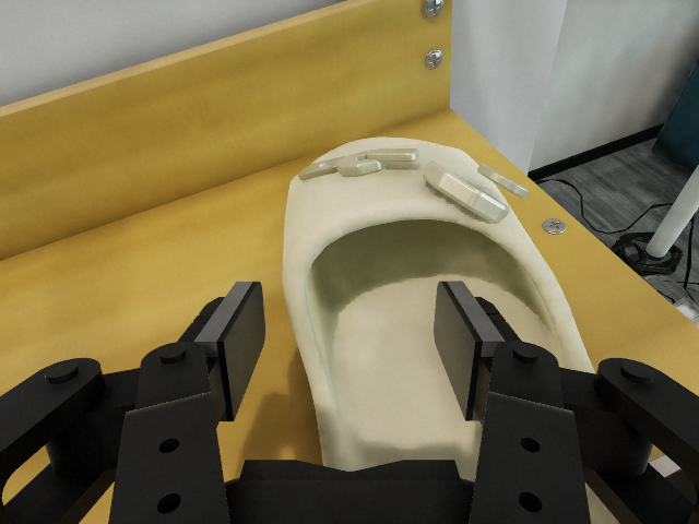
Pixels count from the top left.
up-down alignment to the spot at x=36, y=164, tool frame - 3.1 centimeters up.
closer to fingertips, the spot at x=106, y=218 vs the spot at x=341, y=312 - The spot at x=341, y=312.
the spot at x=36, y=164 along-axis offset from the fingertips - 11.9 centimeters.
the spot at x=36, y=164 lateral side relative to the gripper - Left.
